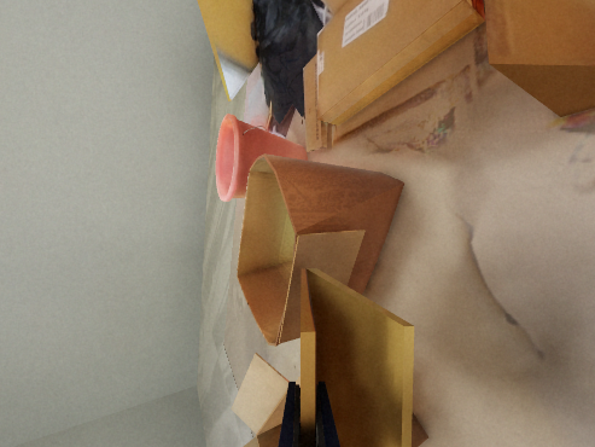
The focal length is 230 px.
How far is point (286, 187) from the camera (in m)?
0.350
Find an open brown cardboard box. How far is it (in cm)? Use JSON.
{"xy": [333, 210], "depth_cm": 37.5}
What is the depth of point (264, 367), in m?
0.492
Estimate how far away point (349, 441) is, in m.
0.166
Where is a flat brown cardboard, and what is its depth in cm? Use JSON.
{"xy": [366, 5], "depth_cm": 52.7}
